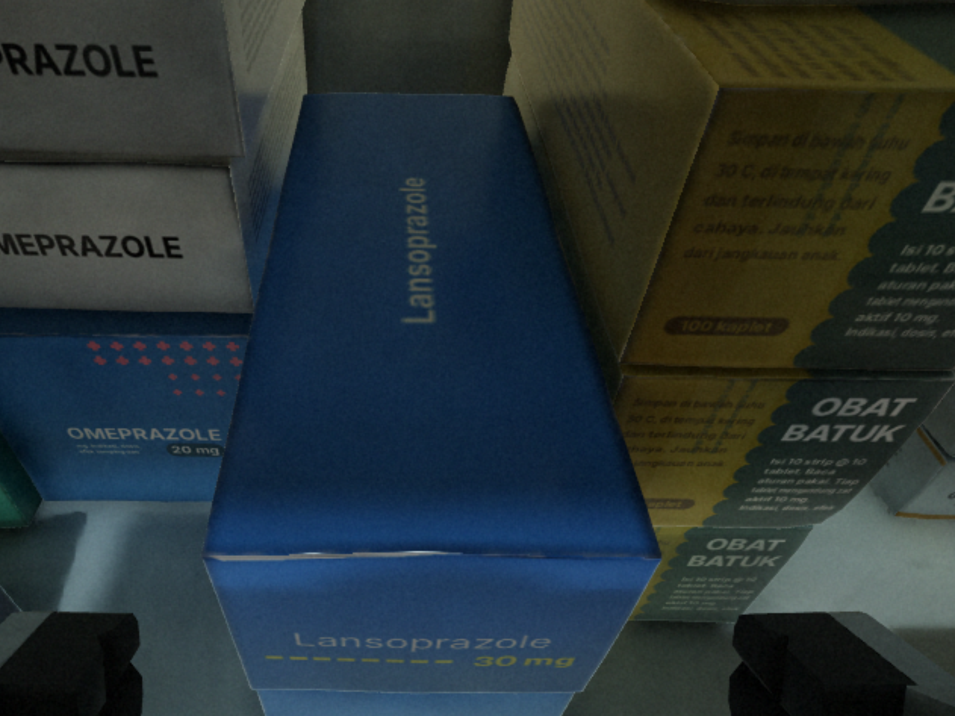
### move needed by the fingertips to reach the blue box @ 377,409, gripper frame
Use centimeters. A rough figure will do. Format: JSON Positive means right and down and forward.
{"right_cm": -1, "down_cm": -2, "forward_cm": 5}

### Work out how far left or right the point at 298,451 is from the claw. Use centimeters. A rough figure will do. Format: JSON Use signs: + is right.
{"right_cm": -2}

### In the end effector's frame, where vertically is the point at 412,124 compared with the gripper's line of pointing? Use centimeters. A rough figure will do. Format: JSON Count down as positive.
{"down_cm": -9}

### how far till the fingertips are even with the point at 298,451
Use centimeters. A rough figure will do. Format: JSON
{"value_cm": 4}

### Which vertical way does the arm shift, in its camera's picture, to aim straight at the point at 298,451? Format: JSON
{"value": "up"}

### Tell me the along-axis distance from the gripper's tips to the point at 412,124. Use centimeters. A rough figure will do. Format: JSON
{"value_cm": 15}

